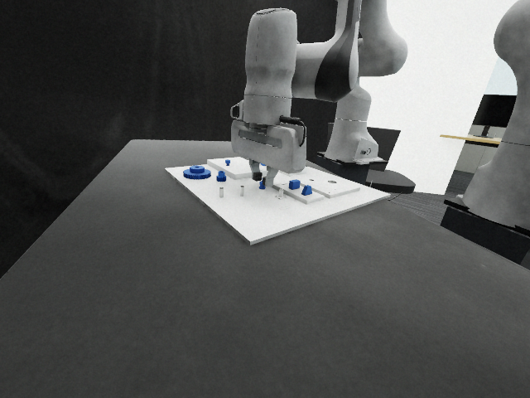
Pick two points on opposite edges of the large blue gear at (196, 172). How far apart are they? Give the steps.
Real size: about 6.2 cm
Edge pixels: (183, 172), (211, 172)
Size in the image = 211 - 183 = 28 px
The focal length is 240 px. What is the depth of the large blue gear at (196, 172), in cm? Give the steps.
Depth = focal length * real size / size in the image = 240 * 6.2 / 28 = 53.1 cm
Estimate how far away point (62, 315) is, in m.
0.20
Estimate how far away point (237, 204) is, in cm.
41.7
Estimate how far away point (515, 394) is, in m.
0.17
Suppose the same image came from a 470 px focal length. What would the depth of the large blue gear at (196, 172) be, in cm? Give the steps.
Depth = focal length * real size / size in the image = 470 * 6.2 / 28 = 104.1 cm
